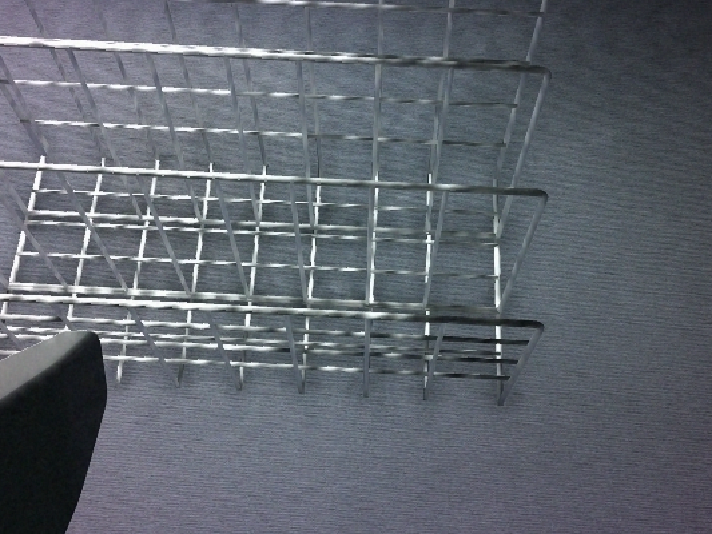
In this photo, of the spot at pixel (679, 187) and the wire dish rack at pixel (249, 55), the more distant one is the spot at pixel (679, 187).
The photo places the spot at pixel (537, 214) at a depth of 318 mm.
Measured from the camera, the spot at pixel (7, 196) is 435 mm away.
Of the spot at pixel (688, 414) and the spot at pixel (612, 112), the shallower in depth is the spot at pixel (688, 414).
Looking through the camera, the spot at pixel (136, 171) is about 308 mm away.
